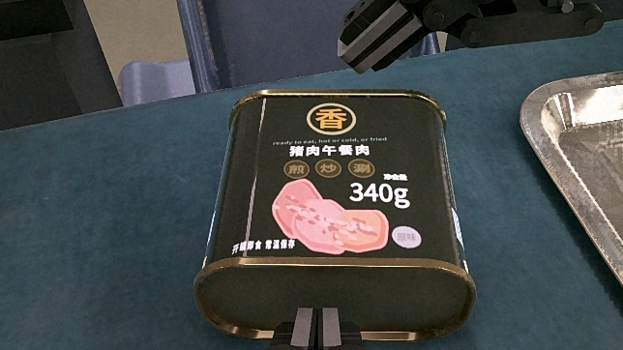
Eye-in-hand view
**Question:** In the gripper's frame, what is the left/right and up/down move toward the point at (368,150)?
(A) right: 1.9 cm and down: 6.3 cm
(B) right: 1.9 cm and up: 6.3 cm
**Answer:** B

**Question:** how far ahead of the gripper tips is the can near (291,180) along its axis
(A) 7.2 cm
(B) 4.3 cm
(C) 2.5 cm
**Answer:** C

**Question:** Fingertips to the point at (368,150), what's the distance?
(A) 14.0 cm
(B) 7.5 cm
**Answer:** B

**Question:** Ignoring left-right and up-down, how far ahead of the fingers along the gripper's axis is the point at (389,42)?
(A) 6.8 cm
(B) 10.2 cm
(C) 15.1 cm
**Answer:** A

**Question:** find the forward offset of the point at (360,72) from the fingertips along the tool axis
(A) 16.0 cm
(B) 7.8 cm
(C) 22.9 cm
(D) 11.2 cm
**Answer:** B

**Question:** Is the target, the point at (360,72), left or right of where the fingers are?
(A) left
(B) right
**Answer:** B

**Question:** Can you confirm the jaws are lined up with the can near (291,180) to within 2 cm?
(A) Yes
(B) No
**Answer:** B

